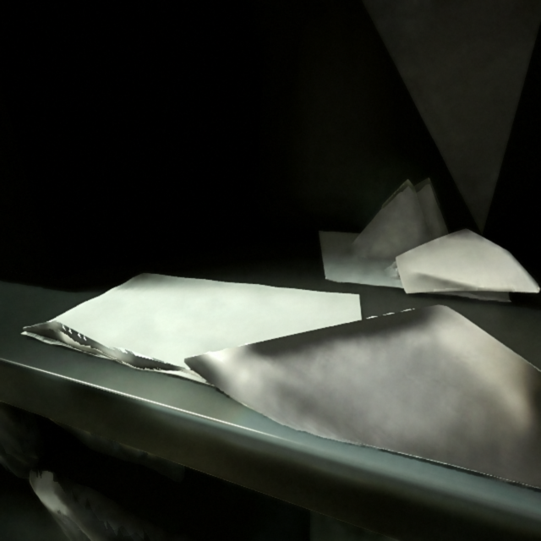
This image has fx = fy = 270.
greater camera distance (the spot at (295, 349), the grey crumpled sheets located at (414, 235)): the grey crumpled sheets located at (414, 235)
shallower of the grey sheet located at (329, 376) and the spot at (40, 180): the grey sheet located at (329, 376)
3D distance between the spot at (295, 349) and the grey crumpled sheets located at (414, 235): 17.2 cm
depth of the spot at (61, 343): 12.0 cm
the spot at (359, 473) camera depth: 7.2 cm
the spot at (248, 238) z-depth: 30.8 cm
